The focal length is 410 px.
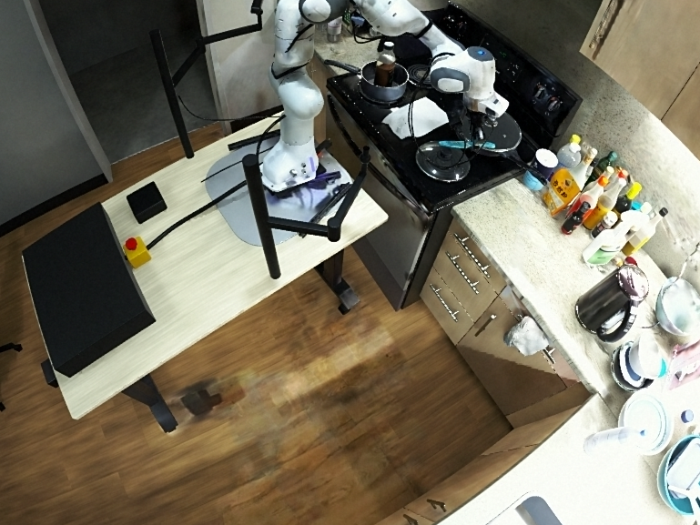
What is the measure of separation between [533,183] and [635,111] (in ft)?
1.55

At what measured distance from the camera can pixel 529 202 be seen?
1387 millimetres

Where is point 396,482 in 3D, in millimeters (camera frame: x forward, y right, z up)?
(1677, 191, -1004)

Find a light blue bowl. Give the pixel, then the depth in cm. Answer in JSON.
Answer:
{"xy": [675, 316], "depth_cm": 116.4}

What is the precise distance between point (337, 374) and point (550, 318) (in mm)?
1084

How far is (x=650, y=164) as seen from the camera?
1.14 meters

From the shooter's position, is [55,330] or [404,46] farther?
[404,46]

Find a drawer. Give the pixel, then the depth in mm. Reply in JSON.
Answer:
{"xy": [459, 280], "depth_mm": 1593}

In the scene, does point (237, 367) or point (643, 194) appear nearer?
point (643, 194)

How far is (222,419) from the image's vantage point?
5.858 feet

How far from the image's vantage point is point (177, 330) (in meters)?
1.14

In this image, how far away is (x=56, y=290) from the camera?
106.5 centimetres

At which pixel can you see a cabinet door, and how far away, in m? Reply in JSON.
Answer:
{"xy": [651, 16], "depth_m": 0.678}

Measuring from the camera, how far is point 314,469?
5.574ft

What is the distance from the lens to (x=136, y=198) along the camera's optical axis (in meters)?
1.30

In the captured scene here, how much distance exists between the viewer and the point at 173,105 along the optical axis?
4.041 ft

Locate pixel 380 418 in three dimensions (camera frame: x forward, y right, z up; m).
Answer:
(1.828, 0.135, -0.730)

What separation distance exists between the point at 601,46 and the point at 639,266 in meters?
0.84

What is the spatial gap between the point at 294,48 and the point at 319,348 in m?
1.41

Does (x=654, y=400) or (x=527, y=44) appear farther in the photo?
(x=527, y=44)
